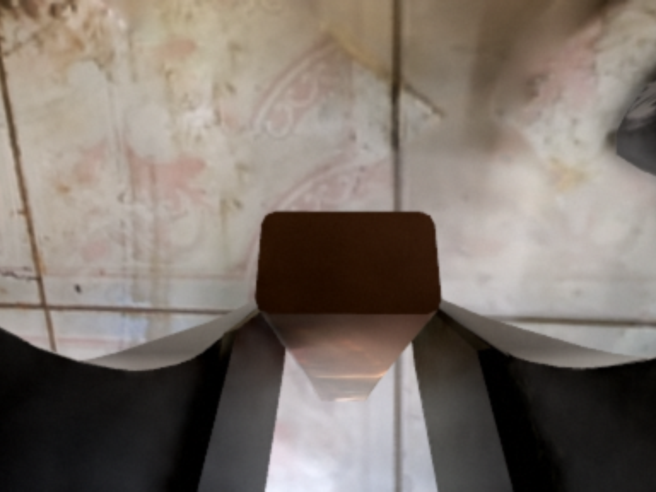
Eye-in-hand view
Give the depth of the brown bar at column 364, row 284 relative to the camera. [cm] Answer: 9 cm.
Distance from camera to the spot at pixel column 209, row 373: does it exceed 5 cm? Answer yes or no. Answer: Yes.
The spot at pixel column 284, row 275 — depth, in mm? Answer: 86 mm.
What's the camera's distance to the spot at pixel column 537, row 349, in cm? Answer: 6 cm.
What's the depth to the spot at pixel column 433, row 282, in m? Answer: 0.09 m.
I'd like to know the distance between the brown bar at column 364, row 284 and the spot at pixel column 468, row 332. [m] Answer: 0.02 m.
